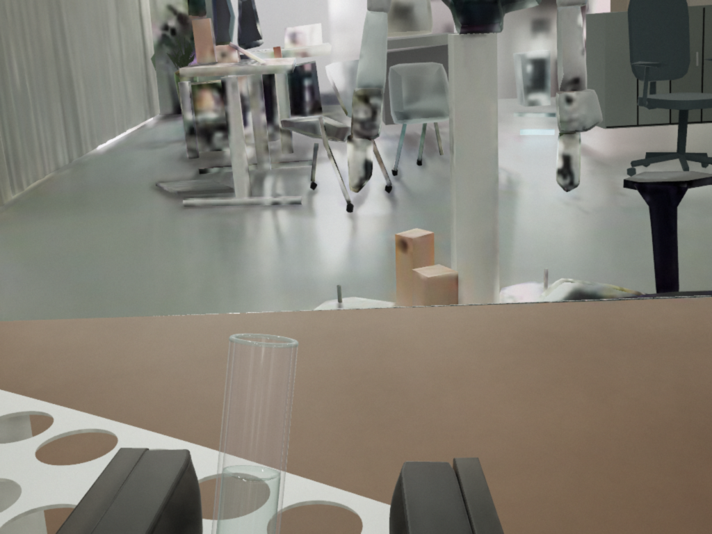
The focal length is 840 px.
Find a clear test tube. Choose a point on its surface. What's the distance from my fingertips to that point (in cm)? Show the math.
Where the fingertips would meet: pixel (300, 493), depth: about 17.2 cm
Clear test tube: pixel (259, 503), depth: about 17.5 cm
Forward = object depth - fingertip depth = 17.5 - 17.2 = 0.3 cm
Right of the fingertips: about -0.9 cm
Down from the fingertips: about 0.3 cm
Distance = sqrt(forward^2 + right^2 + down^2) = sqrt(0.3^2 + (-0.9)^2 + 0.3^2) = 1.0 cm
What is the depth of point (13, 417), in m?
0.280
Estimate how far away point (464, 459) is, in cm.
16.7
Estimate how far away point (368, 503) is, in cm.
21.6
